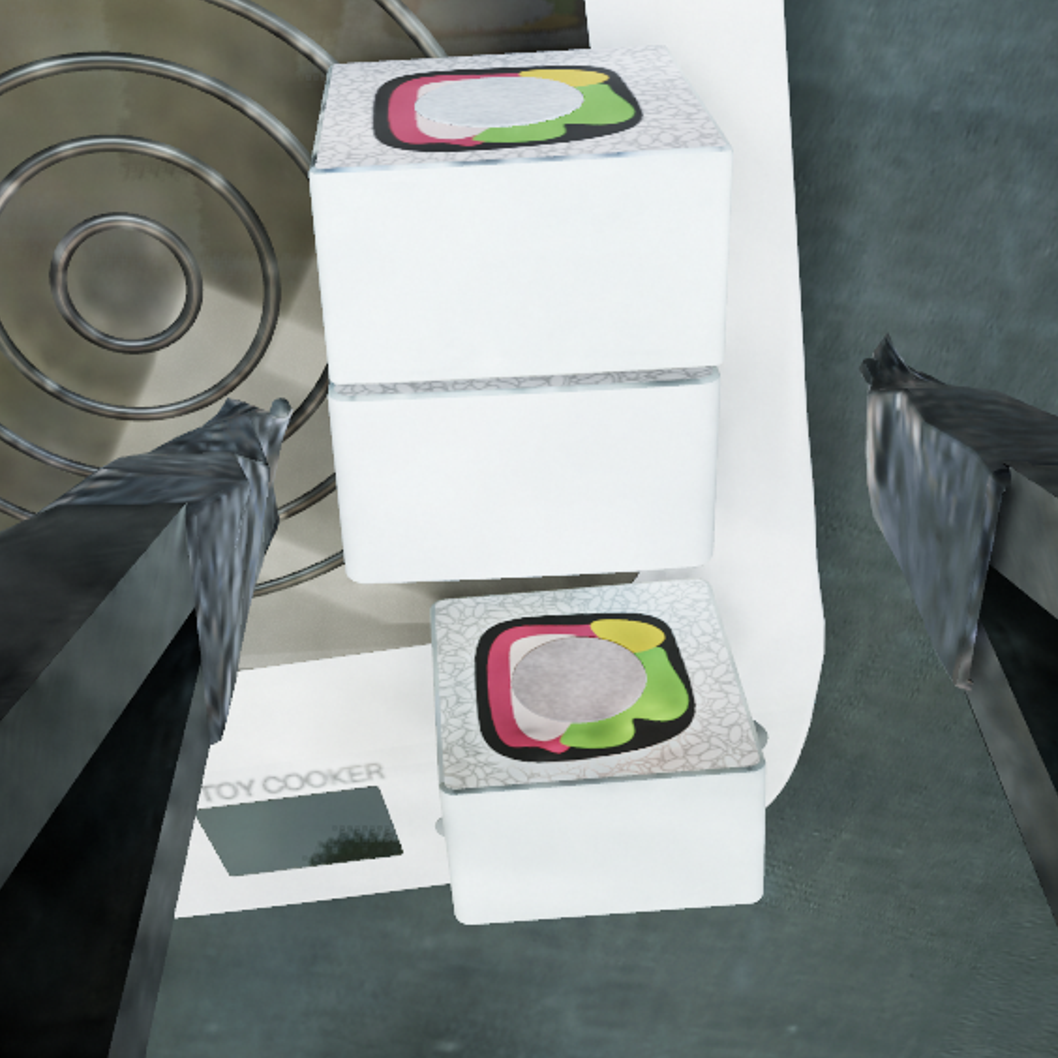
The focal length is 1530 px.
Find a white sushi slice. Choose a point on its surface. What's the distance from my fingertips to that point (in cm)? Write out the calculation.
Where the fingertips would meet: at (572, 418), depth ≈ 15.2 cm
White sushi slice: at (618, 723), depth ≈ 17.5 cm
Forward = object depth - fingertip depth = 17.5 - 15.2 = 2.3 cm
Right of the fingertips ≈ 0.7 cm
Down from the fingertips ≈ 3.4 cm
Total distance = sqrt(forward^2 + right^2 + down^2) = sqrt(2.3^2 + 0.7^2 + 3.4^2) = 4.2 cm
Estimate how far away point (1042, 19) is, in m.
0.196
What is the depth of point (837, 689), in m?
0.250
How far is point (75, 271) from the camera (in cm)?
17.7
